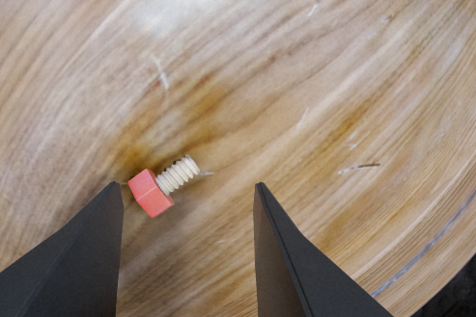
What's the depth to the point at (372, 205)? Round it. 7 inches.
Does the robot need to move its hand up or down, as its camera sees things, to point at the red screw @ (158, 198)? Down.
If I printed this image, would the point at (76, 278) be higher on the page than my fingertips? No.
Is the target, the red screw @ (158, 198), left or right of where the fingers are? Left.
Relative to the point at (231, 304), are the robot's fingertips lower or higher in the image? In the image, the robot's fingertips appear higher than the point at (231, 304).
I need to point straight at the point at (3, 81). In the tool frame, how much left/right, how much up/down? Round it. Shift 4 inches left and 2 inches up.
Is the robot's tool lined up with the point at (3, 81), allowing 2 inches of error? No.
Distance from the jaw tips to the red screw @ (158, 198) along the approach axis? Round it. 1 inch.
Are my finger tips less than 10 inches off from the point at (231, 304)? Yes.
